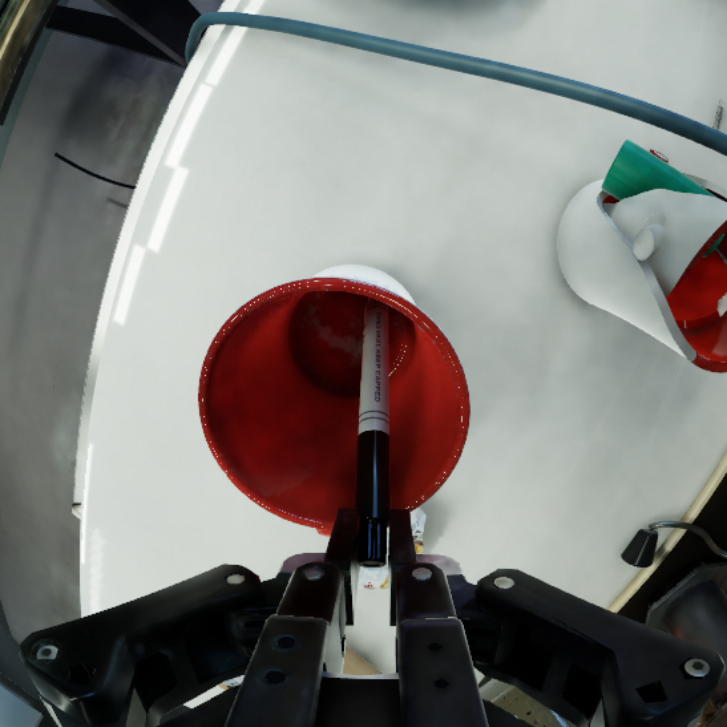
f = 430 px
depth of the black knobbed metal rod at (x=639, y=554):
271 mm
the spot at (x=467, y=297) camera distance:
230 mm
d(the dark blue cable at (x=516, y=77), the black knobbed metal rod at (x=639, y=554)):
344 mm
